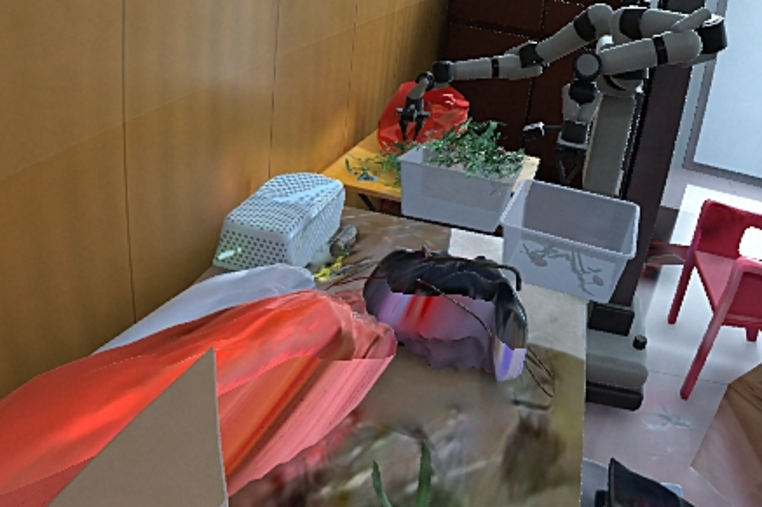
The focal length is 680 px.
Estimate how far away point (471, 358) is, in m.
1.148
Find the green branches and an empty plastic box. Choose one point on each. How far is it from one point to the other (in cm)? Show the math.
Green branches: at (462, 140), depth ≈ 172.9 cm
Empty plastic box: at (586, 227), depth ≈ 159.0 cm
Difference in the image plane ≈ 36.1 cm
Depth difference = 172.9 - 159.0 = 13.9 cm
Distance = √(difference in the image plane² + depth difference²) = √(36.1² + 13.9²) = 38.7 cm
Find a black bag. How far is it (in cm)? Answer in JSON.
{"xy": [419, 328], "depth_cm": 114.6}
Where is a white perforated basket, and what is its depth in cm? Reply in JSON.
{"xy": [276, 239], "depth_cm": 133.4}
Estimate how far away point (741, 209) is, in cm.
208.2
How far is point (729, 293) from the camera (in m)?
1.731
